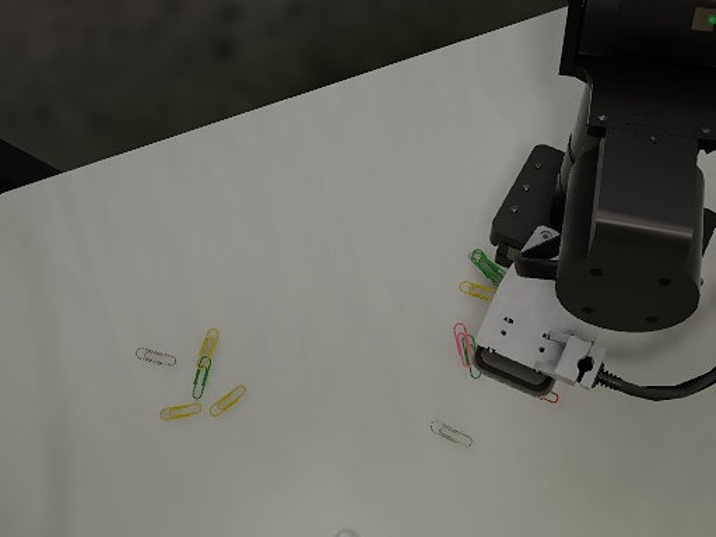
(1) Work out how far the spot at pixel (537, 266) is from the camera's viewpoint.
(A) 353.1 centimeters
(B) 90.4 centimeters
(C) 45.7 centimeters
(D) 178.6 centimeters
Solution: (C)
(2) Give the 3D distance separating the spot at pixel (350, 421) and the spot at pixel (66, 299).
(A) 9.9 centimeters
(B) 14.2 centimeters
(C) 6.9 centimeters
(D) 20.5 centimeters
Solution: (D)
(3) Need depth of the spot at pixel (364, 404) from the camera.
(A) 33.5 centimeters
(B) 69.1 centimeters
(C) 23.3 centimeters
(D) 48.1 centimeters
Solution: (B)
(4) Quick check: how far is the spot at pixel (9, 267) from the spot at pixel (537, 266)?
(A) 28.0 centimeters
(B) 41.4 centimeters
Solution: (B)
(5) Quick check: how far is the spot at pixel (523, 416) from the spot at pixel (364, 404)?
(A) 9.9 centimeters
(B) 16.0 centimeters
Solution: (A)
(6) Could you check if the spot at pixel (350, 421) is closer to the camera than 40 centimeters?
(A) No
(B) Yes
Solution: (A)
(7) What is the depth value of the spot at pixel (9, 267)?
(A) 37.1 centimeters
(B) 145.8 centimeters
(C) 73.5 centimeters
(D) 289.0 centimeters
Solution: (C)
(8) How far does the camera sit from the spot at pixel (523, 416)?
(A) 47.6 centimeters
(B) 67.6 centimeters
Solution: (B)
